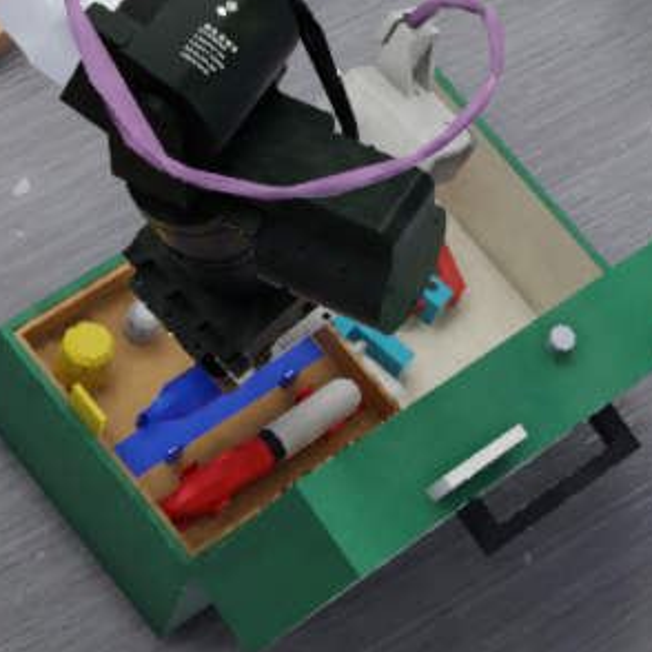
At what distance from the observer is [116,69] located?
1.170 metres

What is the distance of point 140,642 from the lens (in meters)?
1.501

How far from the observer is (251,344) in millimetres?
1341

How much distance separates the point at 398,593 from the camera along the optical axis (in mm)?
1542

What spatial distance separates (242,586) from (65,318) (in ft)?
0.592

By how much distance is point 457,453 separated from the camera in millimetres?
1326

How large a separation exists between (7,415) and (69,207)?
141 millimetres

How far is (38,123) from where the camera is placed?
5.316 feet

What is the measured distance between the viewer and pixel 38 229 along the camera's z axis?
1.591m

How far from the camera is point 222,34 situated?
119.1 centimetres

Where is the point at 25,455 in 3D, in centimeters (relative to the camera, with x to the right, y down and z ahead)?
(-14.6, 6.3, 151.8)

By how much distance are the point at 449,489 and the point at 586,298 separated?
0.412ft

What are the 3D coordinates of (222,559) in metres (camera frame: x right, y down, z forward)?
(-0.046, 0.105, 1.395)
